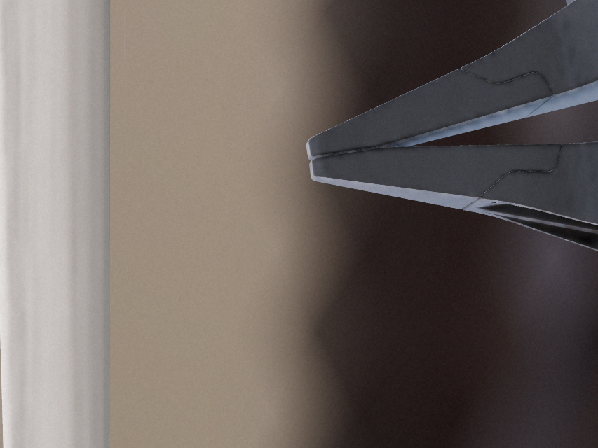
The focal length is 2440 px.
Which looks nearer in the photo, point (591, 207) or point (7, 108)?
point (7, 108)

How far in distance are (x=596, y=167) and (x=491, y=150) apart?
22 mm

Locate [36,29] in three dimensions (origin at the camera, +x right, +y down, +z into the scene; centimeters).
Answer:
(-2.8, -2.0, 25.6)

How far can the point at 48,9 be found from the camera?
25.5 centimetres

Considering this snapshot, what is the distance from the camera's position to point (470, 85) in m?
0.50

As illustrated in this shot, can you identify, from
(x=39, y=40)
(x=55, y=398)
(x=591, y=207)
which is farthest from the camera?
(x=591, y=207)

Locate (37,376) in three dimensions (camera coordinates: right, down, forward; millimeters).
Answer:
(-30, 17, 280)

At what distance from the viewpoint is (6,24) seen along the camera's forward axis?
258 millimetres

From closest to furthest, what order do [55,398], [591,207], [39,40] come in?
[39,40] < [55,398] < [591,207]

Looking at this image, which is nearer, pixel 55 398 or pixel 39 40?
pixel 39 40

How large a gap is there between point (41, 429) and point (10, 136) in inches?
1.52

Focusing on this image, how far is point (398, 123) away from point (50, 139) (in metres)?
0.24

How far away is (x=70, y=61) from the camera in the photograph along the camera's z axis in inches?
10.18

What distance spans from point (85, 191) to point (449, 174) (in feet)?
0.78

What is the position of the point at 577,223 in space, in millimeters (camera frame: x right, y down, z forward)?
(60, 0, 526)

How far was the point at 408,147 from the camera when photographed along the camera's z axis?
0.50 metres

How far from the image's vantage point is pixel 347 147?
50.3 centimetres

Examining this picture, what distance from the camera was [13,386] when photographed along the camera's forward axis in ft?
0.93

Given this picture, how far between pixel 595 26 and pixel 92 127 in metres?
0.24

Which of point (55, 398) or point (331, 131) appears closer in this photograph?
point (55, 398)

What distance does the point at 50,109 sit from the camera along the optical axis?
261 mm

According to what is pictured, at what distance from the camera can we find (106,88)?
0.871ft
